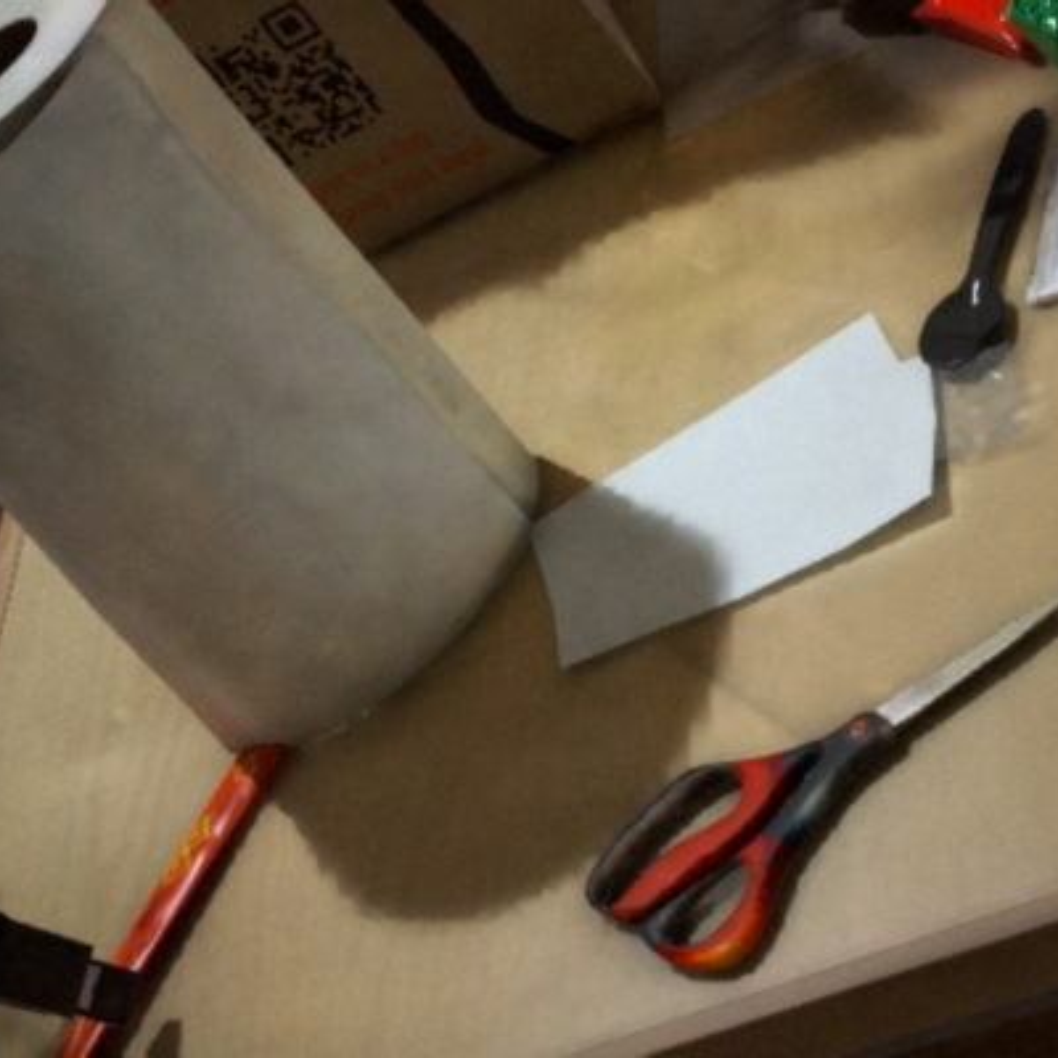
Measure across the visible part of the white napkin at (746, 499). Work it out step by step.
True size ~ 16.9 cm
Endpoints: (555, 619), (928, 386)
Size in pixels = sqrt((928 - 555)**2 + (619 - 386)**2) = 440 px
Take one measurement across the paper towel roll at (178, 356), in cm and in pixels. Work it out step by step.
True size ~ 16.3 cm
Endpoints: (10, 512), (330, 217)
Size in pixels = sqrt((330 - 10)**2 + (512 - 217)**2) = 435 px
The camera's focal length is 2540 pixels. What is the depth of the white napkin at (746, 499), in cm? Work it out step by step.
Distance from the camera = focal length * true size / size in pixels = 2540 * 16.9 / 440 = 97.6 cm
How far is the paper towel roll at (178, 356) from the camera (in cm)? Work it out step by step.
Distance from the camera = focal length * true size / size in pixels = 2540 * 16.3 / 435 = 95.2 cm
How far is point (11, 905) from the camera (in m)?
1.06
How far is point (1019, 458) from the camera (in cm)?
91.6
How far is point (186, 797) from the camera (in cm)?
104.7
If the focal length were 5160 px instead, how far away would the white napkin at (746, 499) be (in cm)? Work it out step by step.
Distance from the camera = focal length * true size / size in pixels = 5160 * 16.9 / 440 = 198.2 cm
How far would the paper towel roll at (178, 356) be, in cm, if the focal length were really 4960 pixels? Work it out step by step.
Distance from the camera = focal length * true size / size in pixels = 4960 * 16.3 / 435 = 185.9 cm
